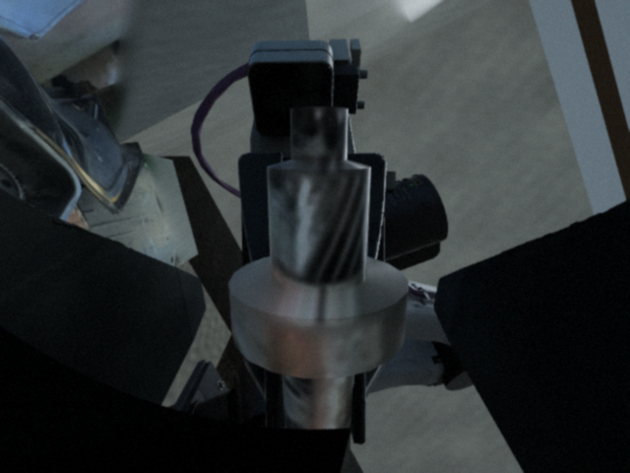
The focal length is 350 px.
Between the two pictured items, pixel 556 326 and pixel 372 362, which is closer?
pixel 556 326

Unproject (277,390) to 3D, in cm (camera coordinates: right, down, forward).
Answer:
(-1.1, 4.5, 10.1)

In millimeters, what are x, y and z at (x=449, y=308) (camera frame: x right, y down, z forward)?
(38, 20, 98)

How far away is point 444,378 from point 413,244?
0.922 feet

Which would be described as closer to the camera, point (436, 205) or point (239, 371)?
point (436, 205)

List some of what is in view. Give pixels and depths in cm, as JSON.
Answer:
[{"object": "splined shaft", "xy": [285, 315], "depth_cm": 7.3}]

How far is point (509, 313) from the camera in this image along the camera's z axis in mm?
70

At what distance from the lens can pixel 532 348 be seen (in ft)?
0.209

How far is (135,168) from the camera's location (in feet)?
2.608

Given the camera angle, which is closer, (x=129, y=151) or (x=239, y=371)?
(x=239, y=371)

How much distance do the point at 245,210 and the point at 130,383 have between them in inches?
3.85

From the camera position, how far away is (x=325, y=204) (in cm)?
7.7

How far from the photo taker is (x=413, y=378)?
17.83 inches

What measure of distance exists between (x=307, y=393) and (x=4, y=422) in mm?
85

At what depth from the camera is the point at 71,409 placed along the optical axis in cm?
1.5

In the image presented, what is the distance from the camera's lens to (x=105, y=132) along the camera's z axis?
0.741 meters

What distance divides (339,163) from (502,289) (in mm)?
44

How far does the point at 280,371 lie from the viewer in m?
0.077
